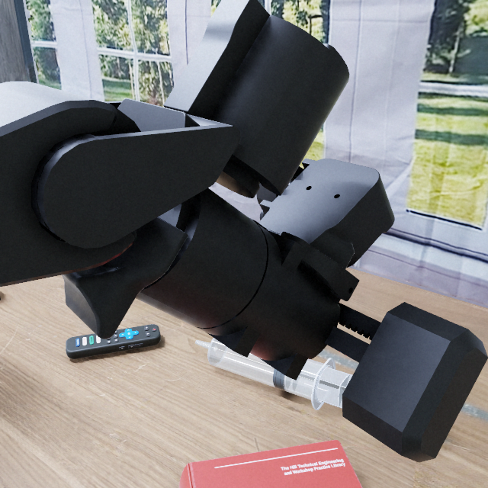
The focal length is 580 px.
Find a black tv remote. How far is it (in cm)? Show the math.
Pixel: (73, 348)
Endpoints: (65, 349), (159, 333)
Apparent size = √((159 - 65)² + (349 - 333)²) = 95 px
Actual size ≈ 13.4 cm
Distance from the camera = focal length · actual size / apparent size = 580 · 13.4 / 95 = 81.8 cm
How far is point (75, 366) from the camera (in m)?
0.815
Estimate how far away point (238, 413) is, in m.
0.711
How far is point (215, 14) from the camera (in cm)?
23.9
